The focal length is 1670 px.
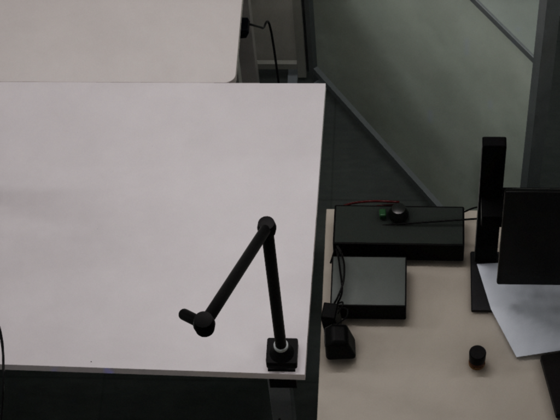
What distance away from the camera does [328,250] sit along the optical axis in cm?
389.9

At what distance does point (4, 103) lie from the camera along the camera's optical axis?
13.646ft

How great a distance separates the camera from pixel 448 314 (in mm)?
3783

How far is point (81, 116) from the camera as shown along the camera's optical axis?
162.22 inches

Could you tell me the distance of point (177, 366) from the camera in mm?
3707

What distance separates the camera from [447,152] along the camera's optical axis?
14.764 ft

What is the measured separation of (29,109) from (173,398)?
2.992 ft

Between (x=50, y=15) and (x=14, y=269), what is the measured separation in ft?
2.542

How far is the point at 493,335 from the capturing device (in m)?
3.745

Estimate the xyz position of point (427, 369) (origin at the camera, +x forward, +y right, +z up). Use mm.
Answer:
(3707, 328, -353)

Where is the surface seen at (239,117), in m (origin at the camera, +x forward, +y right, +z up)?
(4.089, -0.100, 0.225)

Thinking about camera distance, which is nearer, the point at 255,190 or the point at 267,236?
the point at 267,236

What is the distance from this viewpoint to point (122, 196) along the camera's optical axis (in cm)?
397.7

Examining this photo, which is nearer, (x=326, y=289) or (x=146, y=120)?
(x=326, y=289)

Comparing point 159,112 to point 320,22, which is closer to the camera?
point 159,112

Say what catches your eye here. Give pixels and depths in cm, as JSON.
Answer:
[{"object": "small jar", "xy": [478, 362], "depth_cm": 366.8}, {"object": "small desk gadget", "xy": [335, 341], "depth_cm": 366.8}]

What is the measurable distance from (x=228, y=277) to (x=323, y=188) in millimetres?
1903

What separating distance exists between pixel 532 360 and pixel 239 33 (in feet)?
3.820
